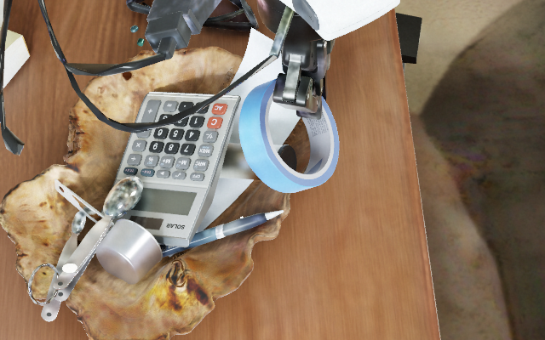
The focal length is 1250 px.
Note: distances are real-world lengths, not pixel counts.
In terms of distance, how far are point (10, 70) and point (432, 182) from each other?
62.0 centimetres

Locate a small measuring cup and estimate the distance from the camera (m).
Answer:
(135, 253), 1.038 m

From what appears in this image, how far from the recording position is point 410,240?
43.20 inches

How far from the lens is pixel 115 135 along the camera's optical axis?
114.8 cm

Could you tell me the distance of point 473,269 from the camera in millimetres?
1544

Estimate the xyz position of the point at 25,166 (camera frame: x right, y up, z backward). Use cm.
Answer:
(-23.2, 0.4, -117.3)

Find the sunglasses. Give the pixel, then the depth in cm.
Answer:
[251, 18], 123.1 cm

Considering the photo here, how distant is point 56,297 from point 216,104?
0.729 feet

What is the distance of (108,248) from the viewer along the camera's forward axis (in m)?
1.038

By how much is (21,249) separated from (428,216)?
0.672 m

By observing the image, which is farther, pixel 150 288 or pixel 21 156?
pixel 21 156

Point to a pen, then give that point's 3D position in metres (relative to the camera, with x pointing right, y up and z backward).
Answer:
(234, 225), at (-0.032, -0.048, -1.067)

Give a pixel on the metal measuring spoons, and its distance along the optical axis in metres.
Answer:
(66, 278), 1.017 metres

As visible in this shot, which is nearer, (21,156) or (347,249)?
(347,249)

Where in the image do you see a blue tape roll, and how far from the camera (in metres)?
(288, 179), 1.015 metres

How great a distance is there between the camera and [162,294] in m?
1.040

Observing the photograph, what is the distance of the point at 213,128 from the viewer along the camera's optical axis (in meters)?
1.099

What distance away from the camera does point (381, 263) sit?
1086 mm

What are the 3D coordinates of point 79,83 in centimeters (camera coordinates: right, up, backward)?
(-19.0, 8.5, -122.6)

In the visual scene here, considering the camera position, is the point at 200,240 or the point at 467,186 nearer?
the point at 200,240

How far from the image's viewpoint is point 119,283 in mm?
1060

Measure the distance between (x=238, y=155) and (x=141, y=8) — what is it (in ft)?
0.794
